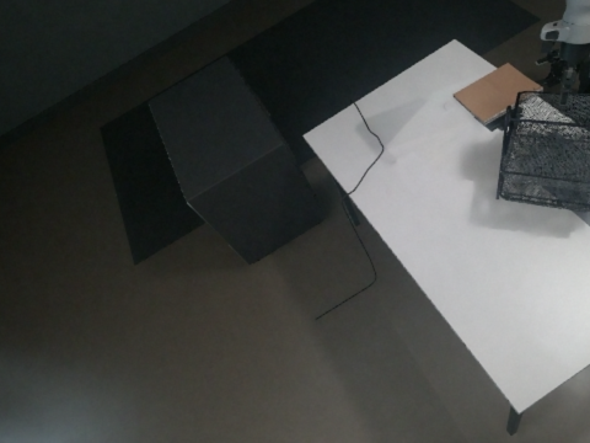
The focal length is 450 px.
| closer one (the spot at pixel (513,21), the spiral notebook near (484,103)) | spiral notebook near (484,103) |
| straight-line distance the spot at pixel (262,113) to the spiral notebook near (484,103) (meters) | 1.01 |
| estimated 3D distance, the spot at pixel (235,299) to the spot at pixel (169,112) (meters) | 1.05 |
| farther from lens, the spot at pixel (545,59) or the spot at pixel (273,165) | spot at pixel (273,165) |
| range to the spot at pixel (315,345) (meters) | 2.20 |
| the spot at pixel (235,299) or the spot at pixel (262,113) farther away | spot at pixel (235,299) |
